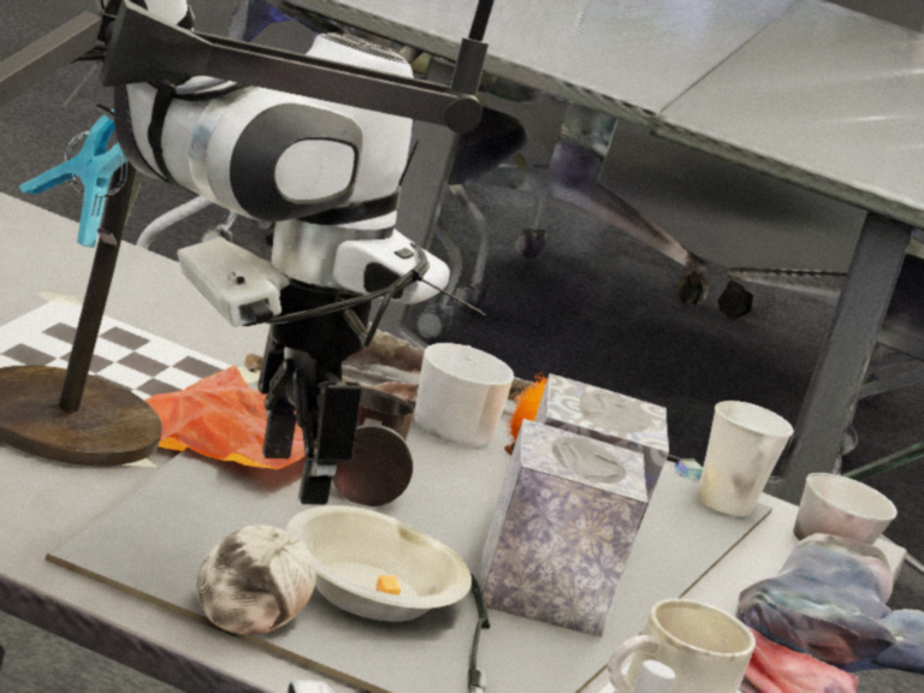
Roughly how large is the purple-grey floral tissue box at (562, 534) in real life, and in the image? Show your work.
True span ~ 16.5 cm
Edge pixels: (536, 620), (592, 439)
Span in pixels = sqrt((592 - 536)**2 + (620 - 439)**2) = 189 px
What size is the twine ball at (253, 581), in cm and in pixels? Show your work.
True span ~ 9.3 cm
Edge pixels: (213, 623), (298, 537)
Span in pixels = sqrt((298 - 213)**2 + (623 - 537)**2) = 121 px
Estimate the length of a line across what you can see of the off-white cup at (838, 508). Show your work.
True span ~ 9.3 cm
Edge pixels: (800, 506), (896, 511)
Span in pixels = sqrt((896 - 800)**2 + (511 - 506)**2) = 96 px
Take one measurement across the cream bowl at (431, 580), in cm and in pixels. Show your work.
True span ~ 15.1 cm
Edge pixels: (287, 523), (449, 604)
Span in pixels = sqrt((449 - 287)**2 + (604 - 523)**2) = 181 px
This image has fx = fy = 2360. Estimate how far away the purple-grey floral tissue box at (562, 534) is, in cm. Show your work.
Distance = focal length * true span / span in pixels = 2360 * 16.5 / 189 = 206.0 cm
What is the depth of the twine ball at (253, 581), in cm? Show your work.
Distance = focal length * true span / span in pixels = 2360 * 9.3 / 121 = 181.4 cm
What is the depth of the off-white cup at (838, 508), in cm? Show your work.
Distance = focal length * true span / span in pixels = 2360 * 9.3 / 96 = 228.6 cm
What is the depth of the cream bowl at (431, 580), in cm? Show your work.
Distance = focal length * true span / span in pixels = 2360 * 15.1 / 181 = 196.9 cm
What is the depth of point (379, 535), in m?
1.98
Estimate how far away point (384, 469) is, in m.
2.08
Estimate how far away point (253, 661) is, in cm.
179.4
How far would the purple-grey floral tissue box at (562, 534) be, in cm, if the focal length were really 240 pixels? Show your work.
Distance = focal length * true span / span in pixels = 240 * 16.5 / 189 = 21.0 cm
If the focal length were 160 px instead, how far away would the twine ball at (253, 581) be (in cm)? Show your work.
Distance = focal length * true span / span in pixels = 160 * 9.3 / 121 = 12.3 cm
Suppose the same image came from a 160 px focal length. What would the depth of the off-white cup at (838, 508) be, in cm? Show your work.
Distance = focal length * true span / span in pixels = 160 * 9.3 / 96 = 15.5 cm
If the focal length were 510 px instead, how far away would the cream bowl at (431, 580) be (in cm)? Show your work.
Distance = focal length * true span / span in pixels = 510 * 15.1 / 181 = 42.5 cm
